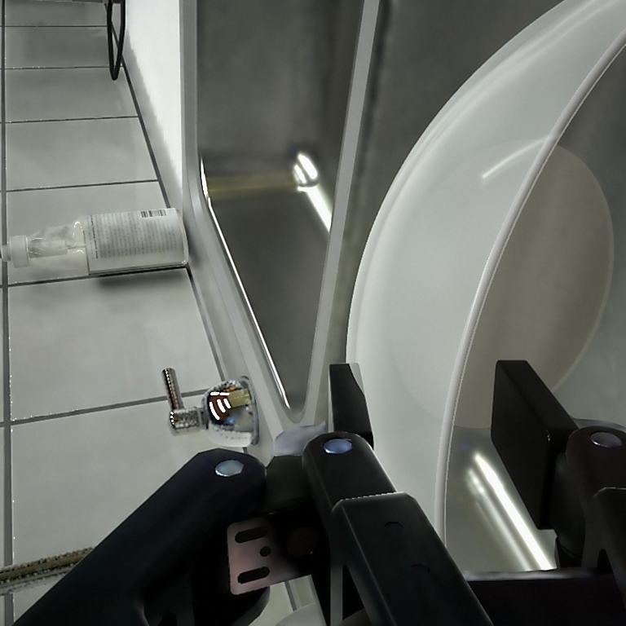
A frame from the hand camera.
- Does the surface at (277, 579) appear deeper in the image than the surface at (160, 269)?
- no
- How far into the scene is the soap pump bottle seen at (63, 248), counting from the camera? Use a full sentence.
- From where the picture was taken, the soap pump bottle seen at (63, 248) is about 29.7 inches away.
- the depth at the faucet handle seen at (183, 417)? Use a full sentence.
- The distance from the camera to the faucet handle seen at (183, 417) is 21.8 inches.
- What's the spatial distance between the surface at (297, 300) and the faucet handle seen at (183, 417)? Use a full sentence.
- In the real scene, the surface at (297, 300) and the faucet handle seen at (183, 417) are separated by 5.3 inches, point to point.
